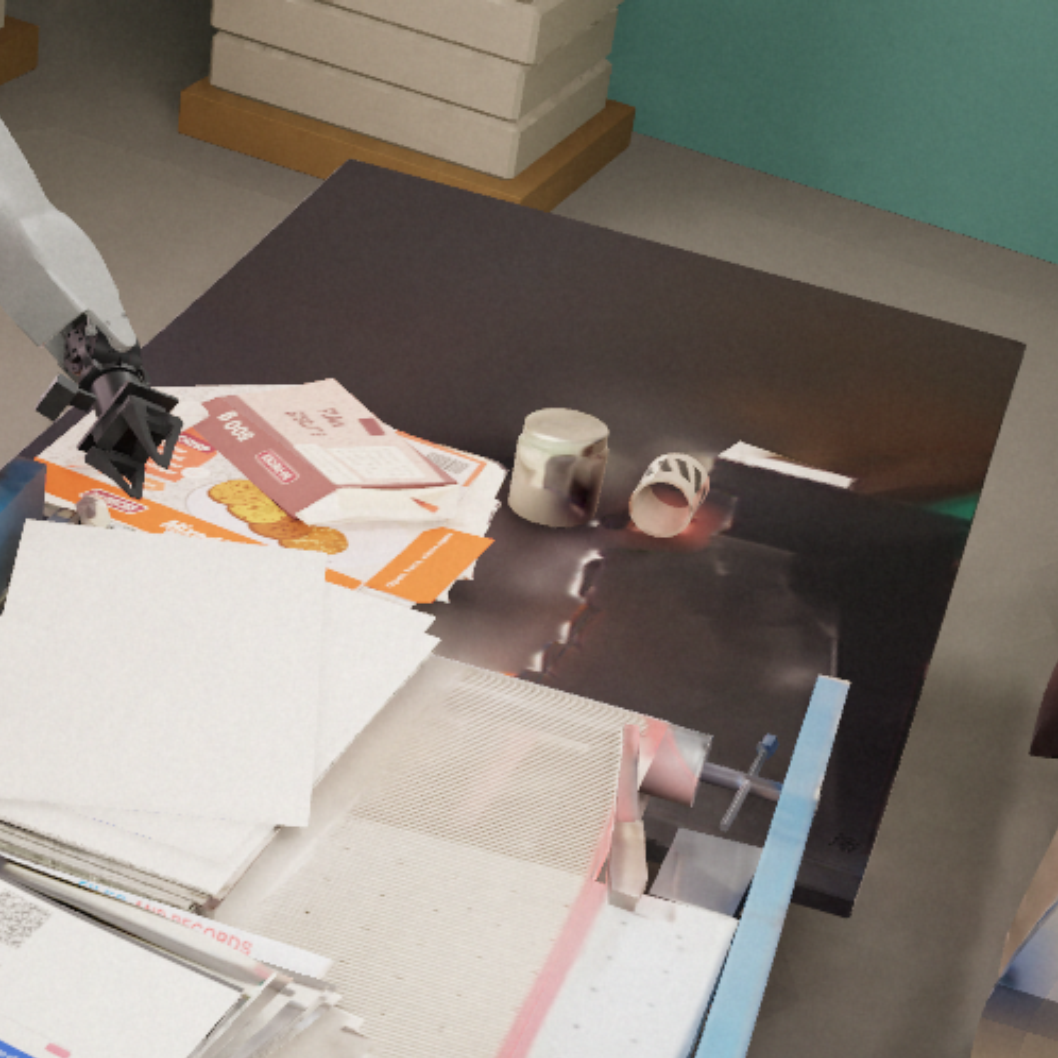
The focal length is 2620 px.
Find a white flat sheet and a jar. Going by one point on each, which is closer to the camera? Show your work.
White flat sheet: at (213, 710), depth ≈ 252.6 cm
Jar: at (566, 485), depth ≈ 337.8 cm
Comparison: 252.6 < 337.8
Closer to the camera: white flat sheet
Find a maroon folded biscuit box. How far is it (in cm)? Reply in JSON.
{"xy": [279, 449], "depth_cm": 313.1}
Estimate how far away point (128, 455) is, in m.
2.841
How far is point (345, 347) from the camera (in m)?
3.725
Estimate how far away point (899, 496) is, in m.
3.686
